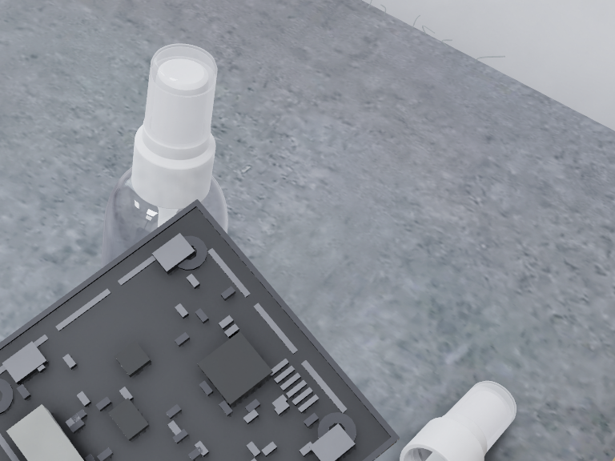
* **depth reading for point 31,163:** 0.483 m
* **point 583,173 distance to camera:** 0.537 m
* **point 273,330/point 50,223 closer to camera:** point 273,330
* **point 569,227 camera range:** 0.509 m
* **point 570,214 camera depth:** 0.516 m
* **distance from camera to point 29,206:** 0.465 m
